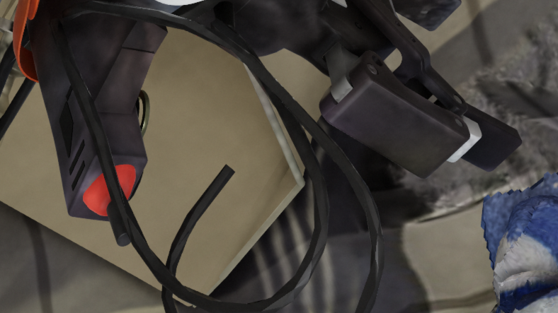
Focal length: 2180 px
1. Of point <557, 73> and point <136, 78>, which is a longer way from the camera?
Point <557, 73>.
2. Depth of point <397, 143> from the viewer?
2.8 feet.
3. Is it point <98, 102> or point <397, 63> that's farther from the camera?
Point <397, 63>.
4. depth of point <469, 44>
4.7 feet.
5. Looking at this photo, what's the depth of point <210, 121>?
4.7 feet.
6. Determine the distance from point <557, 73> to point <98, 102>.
2.0 feet.
